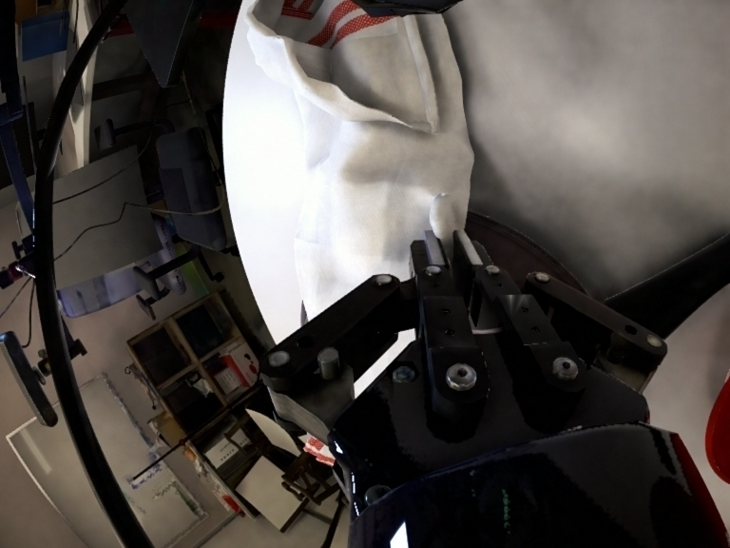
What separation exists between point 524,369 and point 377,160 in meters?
0.142

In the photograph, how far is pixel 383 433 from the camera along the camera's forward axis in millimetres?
70

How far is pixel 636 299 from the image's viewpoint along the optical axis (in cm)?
14.4

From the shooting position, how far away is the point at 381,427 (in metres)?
0.071

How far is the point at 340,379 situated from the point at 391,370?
1.4cm

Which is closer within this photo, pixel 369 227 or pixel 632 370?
pixel 632 370

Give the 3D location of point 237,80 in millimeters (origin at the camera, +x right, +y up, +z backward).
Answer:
(-134, 203, -314)

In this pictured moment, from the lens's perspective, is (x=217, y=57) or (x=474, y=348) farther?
(x=217, y=57)

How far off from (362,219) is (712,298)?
8.85 inches

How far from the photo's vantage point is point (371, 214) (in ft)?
0.584

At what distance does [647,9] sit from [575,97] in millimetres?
73

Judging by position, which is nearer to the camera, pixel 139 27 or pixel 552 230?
pixel 552 230

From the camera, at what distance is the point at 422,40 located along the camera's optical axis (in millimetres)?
176

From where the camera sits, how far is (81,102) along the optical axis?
0.730 metres

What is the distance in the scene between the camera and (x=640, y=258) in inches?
6.67

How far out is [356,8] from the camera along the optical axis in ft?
0.549

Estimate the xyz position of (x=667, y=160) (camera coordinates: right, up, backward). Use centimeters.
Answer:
(16.8, 6.3, -13.7)
